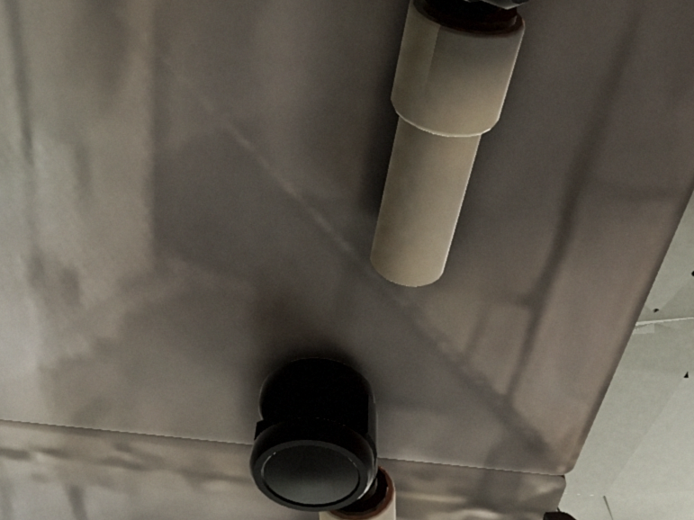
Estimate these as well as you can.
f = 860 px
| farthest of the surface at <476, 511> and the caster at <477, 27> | surface at <476, 511> |
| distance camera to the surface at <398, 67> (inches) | 6.1 |
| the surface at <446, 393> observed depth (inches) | 8.6 |
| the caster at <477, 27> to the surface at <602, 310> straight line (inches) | 3.4 |
